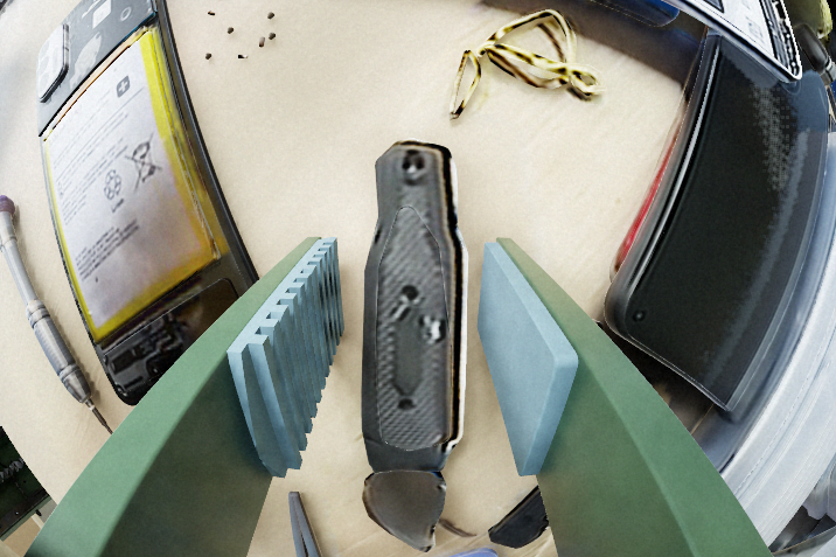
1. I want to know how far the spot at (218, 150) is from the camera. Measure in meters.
approximately 0.081 meters
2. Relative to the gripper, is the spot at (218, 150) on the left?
yep
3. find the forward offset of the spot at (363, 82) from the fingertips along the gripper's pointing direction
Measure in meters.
approximately 0.017 meters
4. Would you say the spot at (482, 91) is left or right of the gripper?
right
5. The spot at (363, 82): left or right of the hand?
left
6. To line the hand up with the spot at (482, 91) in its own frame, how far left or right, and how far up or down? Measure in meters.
0.019 meters right and 0.047 meters up
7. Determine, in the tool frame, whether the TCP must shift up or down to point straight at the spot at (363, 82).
up
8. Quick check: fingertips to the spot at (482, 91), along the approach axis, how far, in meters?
approximately 0.016 meters
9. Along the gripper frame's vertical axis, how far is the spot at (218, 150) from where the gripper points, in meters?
0.035 meters up
